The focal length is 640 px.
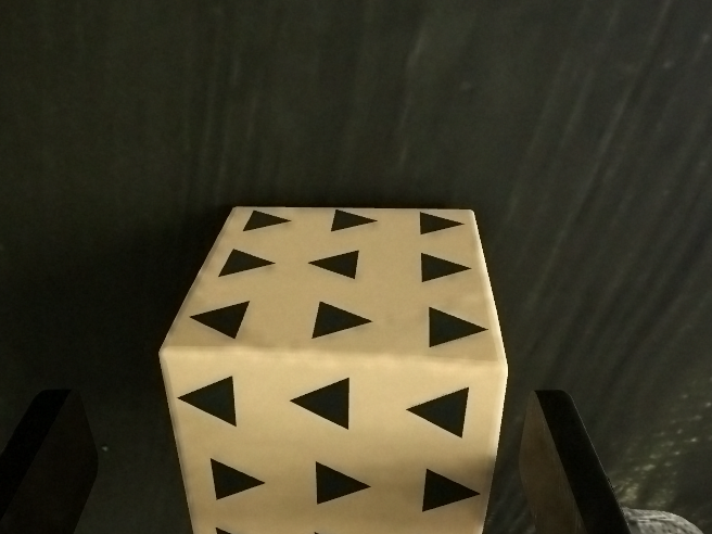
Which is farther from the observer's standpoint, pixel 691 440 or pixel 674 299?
pixel 691 440

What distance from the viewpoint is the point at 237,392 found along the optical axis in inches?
4.17

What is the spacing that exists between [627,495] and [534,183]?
0.107 metres

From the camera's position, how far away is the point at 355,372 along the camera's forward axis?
0.102 metres

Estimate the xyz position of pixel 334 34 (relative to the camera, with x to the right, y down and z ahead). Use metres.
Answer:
(-0.004, -0.049, 0.136)

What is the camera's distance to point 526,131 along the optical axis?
14.5cm

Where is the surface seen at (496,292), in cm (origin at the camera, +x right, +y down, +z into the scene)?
(3.6, 0.7, 16.4)

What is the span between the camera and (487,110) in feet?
0.469

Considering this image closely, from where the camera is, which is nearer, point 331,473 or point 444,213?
point 331,473

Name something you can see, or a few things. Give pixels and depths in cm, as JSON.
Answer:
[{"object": "puzzle cube", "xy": [394, 366], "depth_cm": 10.1}]

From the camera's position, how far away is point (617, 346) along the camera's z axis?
0.171 m

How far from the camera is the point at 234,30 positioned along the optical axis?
0.136 meters

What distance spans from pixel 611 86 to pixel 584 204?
0.027 metres

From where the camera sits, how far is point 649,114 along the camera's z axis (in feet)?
0.468

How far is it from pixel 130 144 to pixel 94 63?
0.061 feet

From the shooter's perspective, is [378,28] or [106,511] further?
[106,511]

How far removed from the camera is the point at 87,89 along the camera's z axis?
0.468 ft

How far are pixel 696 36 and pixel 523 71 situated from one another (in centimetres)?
3.5
